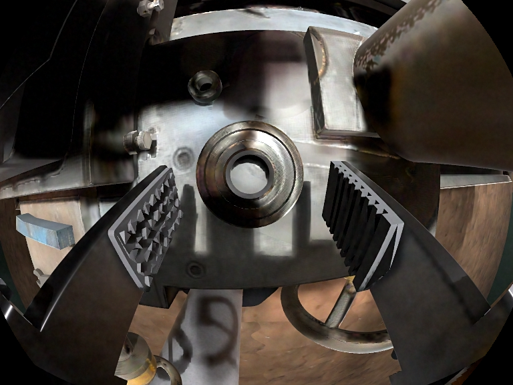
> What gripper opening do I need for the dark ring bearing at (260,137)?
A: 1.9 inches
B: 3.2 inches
A: 1.9 inches
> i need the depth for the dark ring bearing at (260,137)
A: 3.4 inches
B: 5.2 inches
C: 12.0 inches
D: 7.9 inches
A: 3.4 inches
